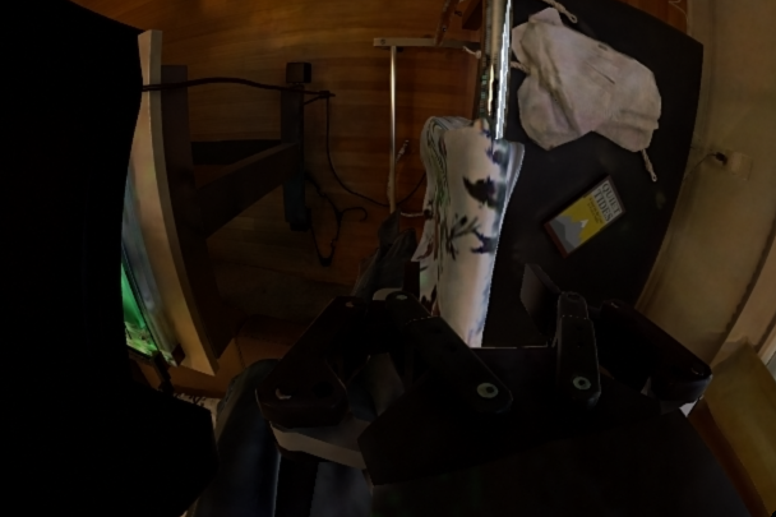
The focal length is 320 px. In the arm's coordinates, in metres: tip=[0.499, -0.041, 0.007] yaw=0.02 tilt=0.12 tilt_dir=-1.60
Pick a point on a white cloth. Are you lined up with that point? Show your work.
White cloth: at (550, 102)
Where the gripper would land: (464, 247)
Offset right in the image ≈ 0.190 m
Offset up in the image ≈ 0.104 m
Image right, in the arm's axes = (cos(yaw), sin(yaw)) = (cos(0.02), sin(0.02)) = (1.000, 0.020)
Image up, in the arm's axes = (-sin(yaw), cos(yaw)) = (-0.020, 1.000)
Move = offset right * image right + offset up * image up = 0.190 * (1.000, 0.020) + 0.104 * (-0.020, 1.000) = (0.188, 0.108) m
Target = tip + move = (0.499, -0.041) + (0.188, 0.108) = (0.687, 0.067) m
Length of the move = sqrt(0.188^2 + 0.108^2) = 0.217 m
Lined up (within 0.02 m)? 0.217 >= 0.02, so no
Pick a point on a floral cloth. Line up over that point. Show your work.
Floral cloth: at (460, 194)
Where the gripper would land: (464, 247)
Offset right in the image ≈ -0.005 m
Offset up in the image ≈ 0.033 m
Image right, in the arm's axes = (cos(yaw), sin(yaw)) = (cos(0.02), sin(0.02)) = (1.000, 0.020)
Image up, in the arm's axes = (-sin(yaw), cos(yaw)) = (-0.020, 1.000)
Move = offset right * image right + offset up * image up = -0.005 * (1.000, 0.020) + 0.033 * (-0.020, 1.000) = (-0.006, 0.033) m
Target = tip + move = (0.499, -0.041) + (-0.006, 0.033) = (0.493, -0.008) m
Length of the move = sqrt((-0.006)^2 + 0.033^2) = 0.034 m
Lined up before moving (within 0.02 m)? 0.034 >= 0.02, so no
